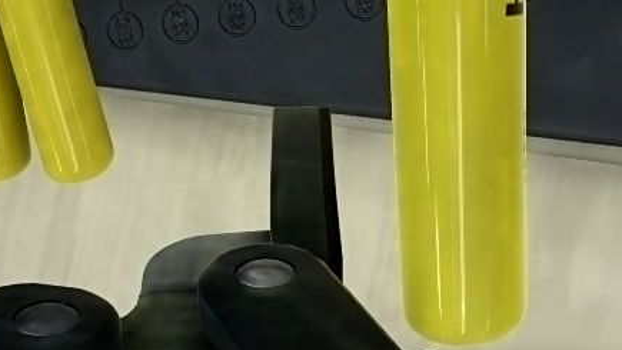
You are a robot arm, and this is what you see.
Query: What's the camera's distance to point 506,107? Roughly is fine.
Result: 8 inches
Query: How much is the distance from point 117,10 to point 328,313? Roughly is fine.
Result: 10 inches
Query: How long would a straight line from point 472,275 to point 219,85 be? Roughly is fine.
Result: 7 inches
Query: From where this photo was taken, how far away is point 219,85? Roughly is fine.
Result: 14 inches
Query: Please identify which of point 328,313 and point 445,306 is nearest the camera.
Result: point 328,313
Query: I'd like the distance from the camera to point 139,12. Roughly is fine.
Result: 14 inches
